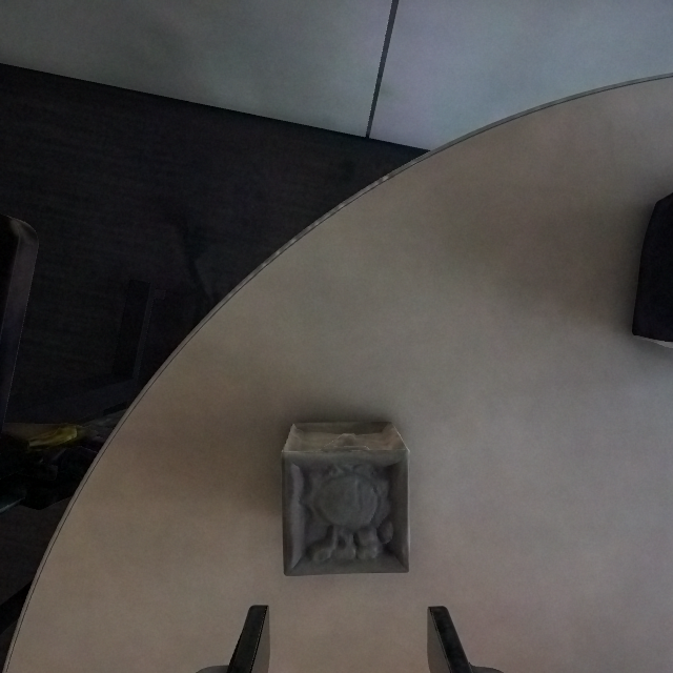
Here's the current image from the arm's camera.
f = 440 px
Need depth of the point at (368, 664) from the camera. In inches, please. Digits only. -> 9.7
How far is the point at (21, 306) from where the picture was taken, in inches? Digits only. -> 12.7
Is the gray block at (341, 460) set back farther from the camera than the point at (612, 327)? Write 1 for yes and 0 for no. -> 0
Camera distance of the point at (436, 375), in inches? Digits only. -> 9.5
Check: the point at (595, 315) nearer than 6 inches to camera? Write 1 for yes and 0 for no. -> 0
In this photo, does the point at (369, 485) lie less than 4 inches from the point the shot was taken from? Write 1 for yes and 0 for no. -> 0
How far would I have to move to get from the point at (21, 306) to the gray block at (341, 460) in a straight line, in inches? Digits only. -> 10.9
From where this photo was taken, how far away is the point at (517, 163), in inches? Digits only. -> 9.4
